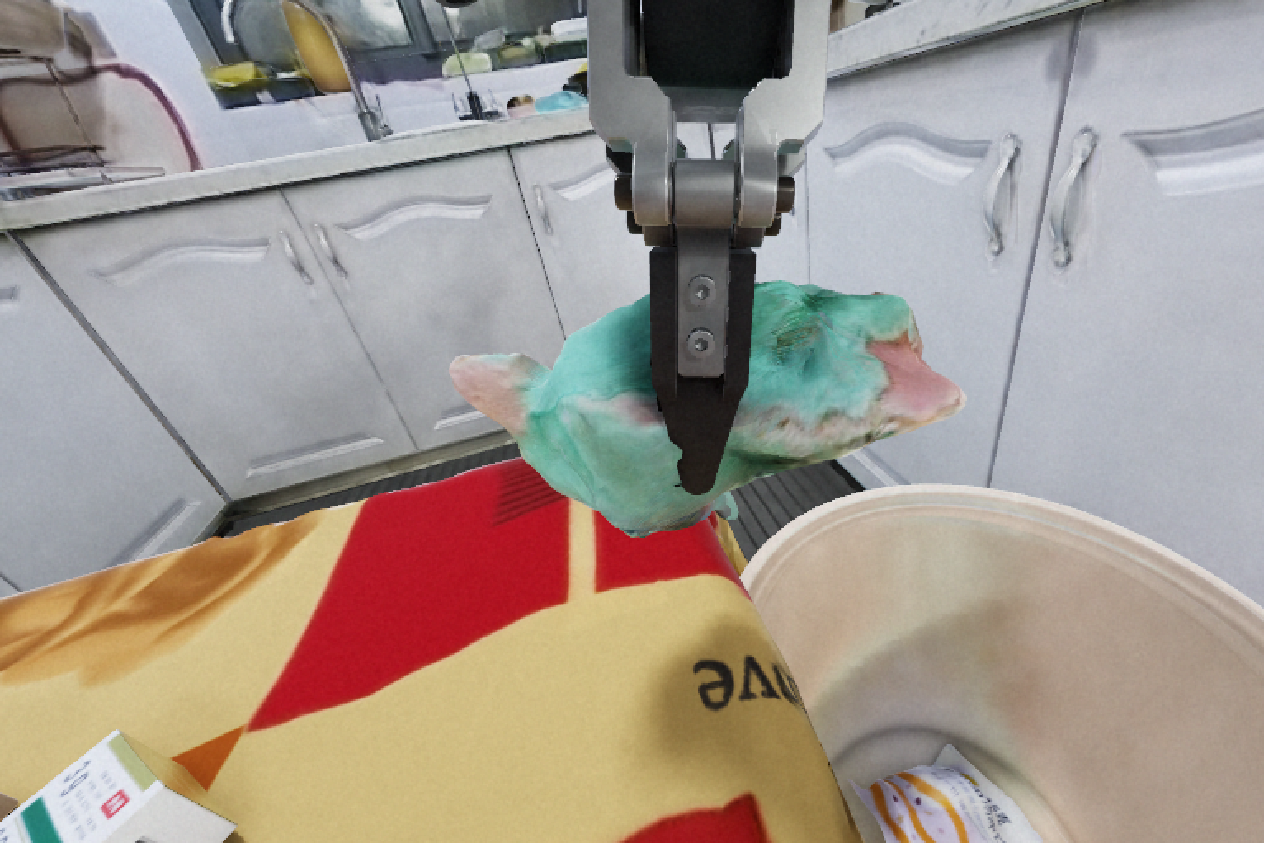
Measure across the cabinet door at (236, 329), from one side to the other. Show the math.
True size: about 48.1 cm
Edges: (137, 382), (329, 281)
Size in pixels = sqrt((329 - 137)^2 + (382 - 281)^2) = 217 px
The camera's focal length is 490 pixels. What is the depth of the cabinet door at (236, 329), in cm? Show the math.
Distance from the camera = focal length * true size / size in pixels = 490 * 48.1 / 217 = 108.6 cm
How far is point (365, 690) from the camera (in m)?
0.20
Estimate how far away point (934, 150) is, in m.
0.57
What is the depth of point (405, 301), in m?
1.18
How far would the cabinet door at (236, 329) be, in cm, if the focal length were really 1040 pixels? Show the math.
Distance from the camera = focal length * true size / size in pixels = 1040 * 48.1 / 217 = 230.5 cm
